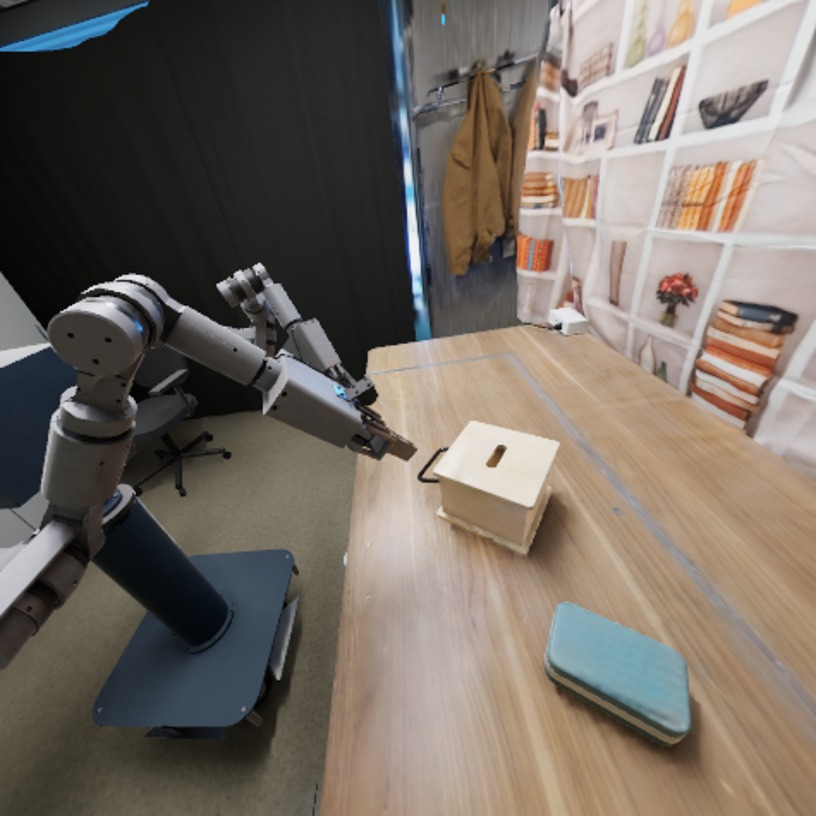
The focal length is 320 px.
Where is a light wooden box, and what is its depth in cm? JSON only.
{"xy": [512, 504], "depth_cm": 43.9}
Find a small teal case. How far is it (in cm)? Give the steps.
Position in the image: (603, 657)
Edges: (599, 709), (642, 634)
Apparent span = √((642 - 599)² + (709 - 634)²) = 86 px
Actual span ≈ 8.7 cm
Distance = focal length × actual span / apparent span = 320 × 8.7 / 86 = 32.4 cm
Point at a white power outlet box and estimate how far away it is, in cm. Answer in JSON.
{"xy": [576, 325], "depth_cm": 103.5}
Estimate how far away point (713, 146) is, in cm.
57.6
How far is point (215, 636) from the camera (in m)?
1.060
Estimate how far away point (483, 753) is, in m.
0.325
